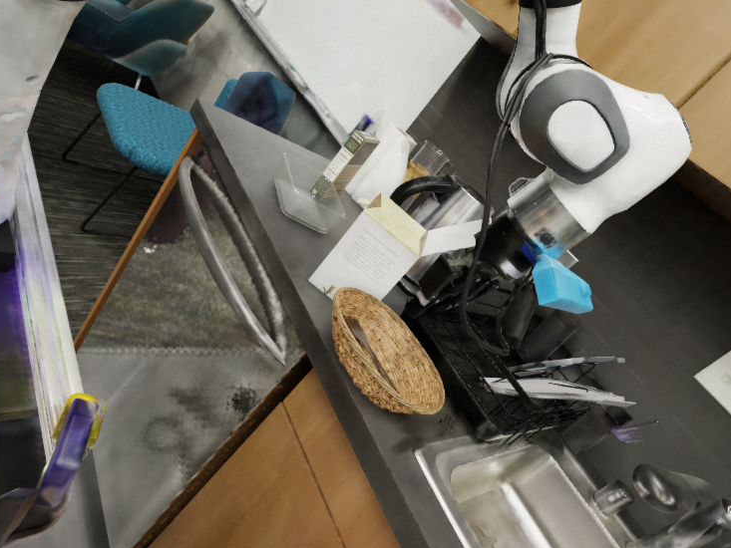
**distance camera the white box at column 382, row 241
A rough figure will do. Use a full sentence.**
The white box at column 382, row 241 sits 74 cm from the camera.

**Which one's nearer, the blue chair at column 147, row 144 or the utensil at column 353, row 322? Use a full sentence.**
Depth-wise, of the blue chair at column 147, row 144 and the utensil at column 353, row 322, the nearer is the utensil.

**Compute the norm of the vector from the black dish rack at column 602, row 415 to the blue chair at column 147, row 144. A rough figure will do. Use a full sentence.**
The distance of the black dish rack at column 602, row 415 from the blue chair at column 147, row 144 is about 157 cm.

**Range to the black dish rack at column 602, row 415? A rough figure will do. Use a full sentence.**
In this image, the depth of the black dish rack at column 602, row 415 is roughly 81 cm.

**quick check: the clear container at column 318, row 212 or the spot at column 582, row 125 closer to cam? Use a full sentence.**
Checking the clear container at column 318, row 212 against the spot at column 582, row 125, the one with less depth is the spot at column 582, row 125.

